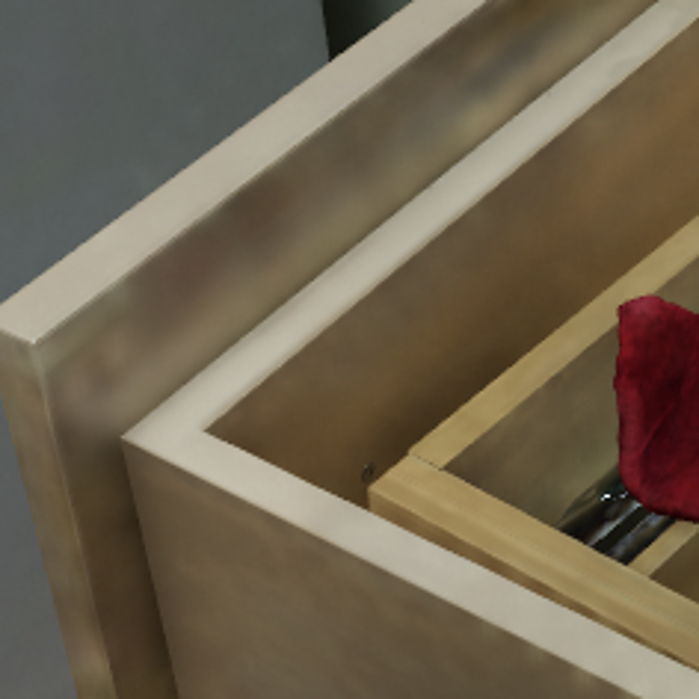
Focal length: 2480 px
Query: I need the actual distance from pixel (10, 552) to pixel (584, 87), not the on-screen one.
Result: The actual distance between pixel (10, 552) and pixel (584, 87) is close to 87.6 cm.
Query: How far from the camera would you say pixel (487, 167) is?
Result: Pixel (487, 167) lies at roughly 70.0 cm from the camera.
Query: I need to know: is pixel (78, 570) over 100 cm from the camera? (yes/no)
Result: No
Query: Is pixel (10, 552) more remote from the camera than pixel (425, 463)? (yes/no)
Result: Yes
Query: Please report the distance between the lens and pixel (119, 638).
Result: The distance between the lens and pixel (119, 638) is 65.6 cm.
